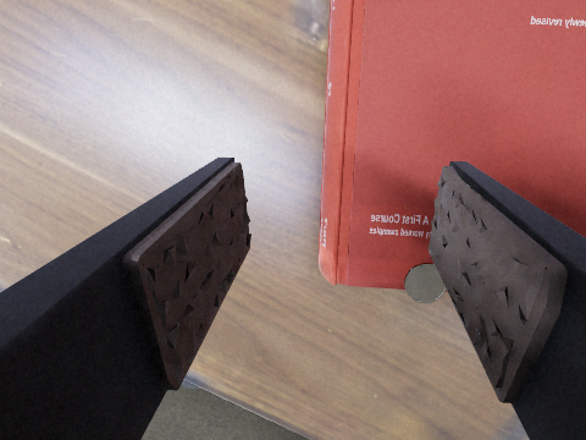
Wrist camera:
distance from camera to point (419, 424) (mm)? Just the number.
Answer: 246
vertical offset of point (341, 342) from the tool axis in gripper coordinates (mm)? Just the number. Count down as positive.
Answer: +149
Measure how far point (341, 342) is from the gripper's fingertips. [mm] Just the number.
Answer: 177
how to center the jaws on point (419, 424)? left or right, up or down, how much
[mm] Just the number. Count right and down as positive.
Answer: (+65, +216)
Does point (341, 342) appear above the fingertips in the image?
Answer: no
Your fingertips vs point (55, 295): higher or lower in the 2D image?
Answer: higher
